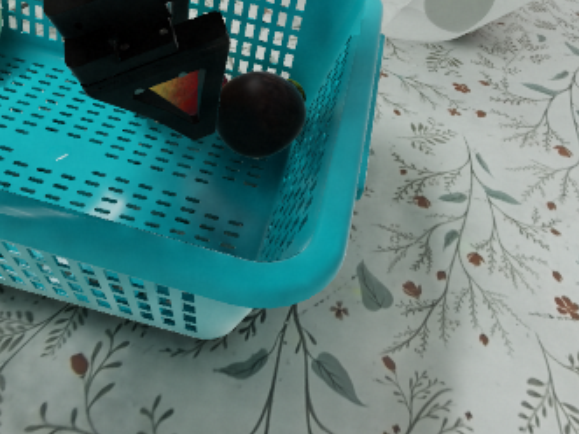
Operator: What's the z-distance of the point at x=431, y=76 from the camera in m? Answer in a sentence.
Robot: That's 0.483 metres.
Operator: What is the Euclidean distance between the dark purple mangosteen near x=263, y=121 and the point at x=431, y=76 in m? Tell me briefly.
Robot: Around 0.235 metres, point to point.
Operator: Compute the depth of the dark purple mangosteen near x=263, y=121 in camera coordinates. Use m. Tell me briefly.
Robot: Estimated at 0.320 metres.
Operator: I need the depth offset of the point at x=221, y=181 relative to the point at x=198, y=424, please. Use m. Answer in a sentence.
Robot: Depth difference is 0.097 metres.
Operator: distance from camera to the point at x=51, y=84 in m? Answer in a sentence.
Robot: I'd estimate 0.371 metres.
